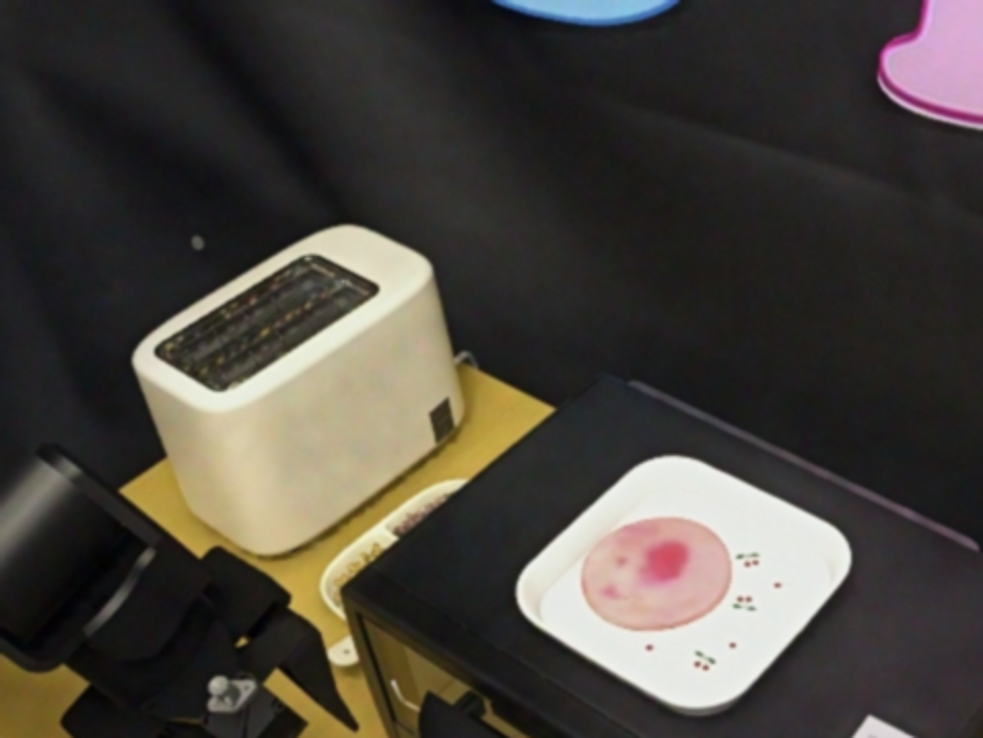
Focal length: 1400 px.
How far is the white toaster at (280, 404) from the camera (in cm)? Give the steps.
Real span ≈ 23.7 cm
Endpoints: (173, 471), (440, 307)
Span in the image = sqrt((440 - 173)^2 + (471 - 307)^2) = 313 px
Depth = focal length * real span / span in the image = 1400 * 23.7 / 313 = 106.0 cm
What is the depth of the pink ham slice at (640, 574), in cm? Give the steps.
Real span ≈ 8.3 cm
Endpoints: (581, 574), (731, 574)
Span in the image = 731 - 581 = 150 px
Depth = focal length * real span / span in the image = 1400 * 8.3 / 150 = 77.5 cm
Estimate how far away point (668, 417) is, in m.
0.876
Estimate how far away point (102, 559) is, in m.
0.564
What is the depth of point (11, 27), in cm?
128.7
